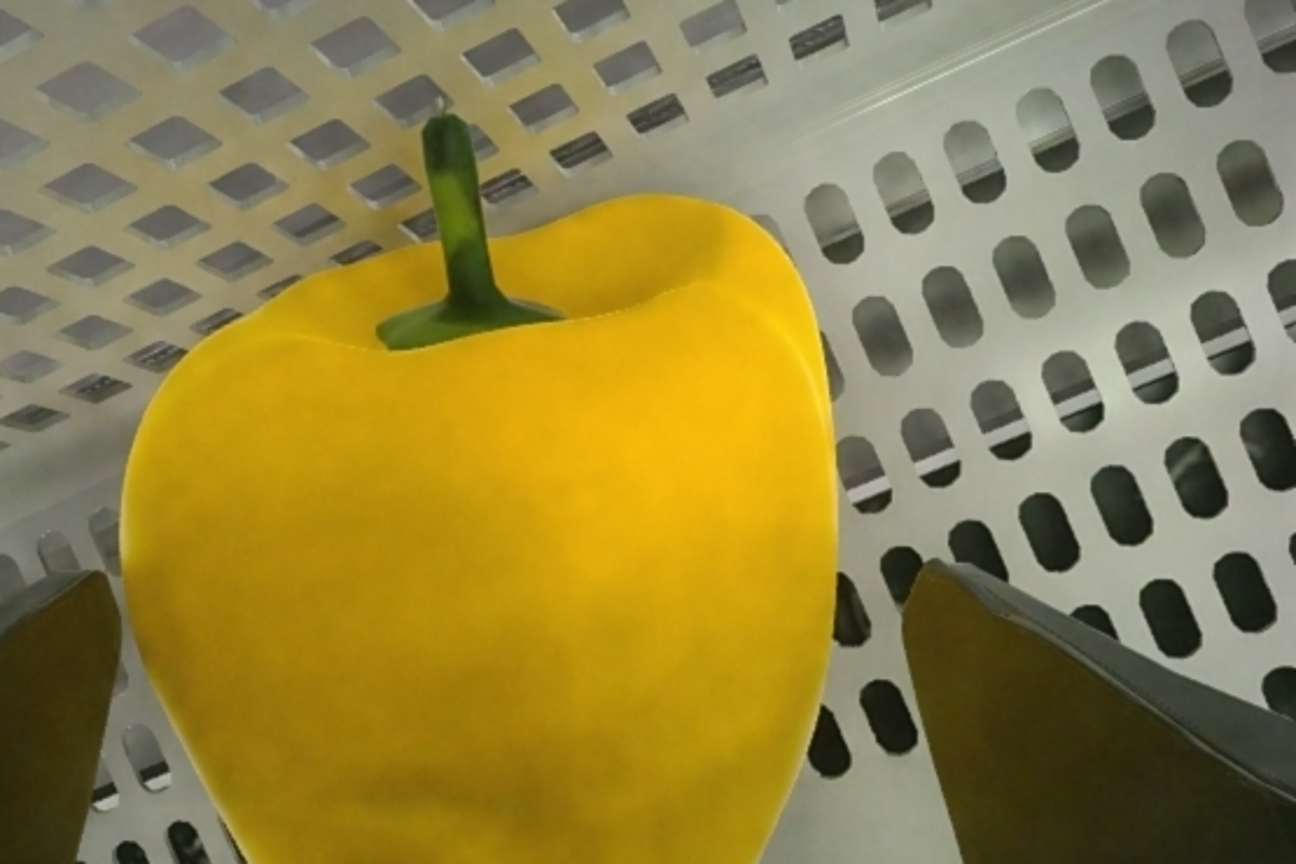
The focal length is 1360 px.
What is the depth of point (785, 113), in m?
0.174
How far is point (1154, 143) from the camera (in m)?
0.168
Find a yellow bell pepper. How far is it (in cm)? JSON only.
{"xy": [421, 468], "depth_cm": 11.2}
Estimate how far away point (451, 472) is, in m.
0.111
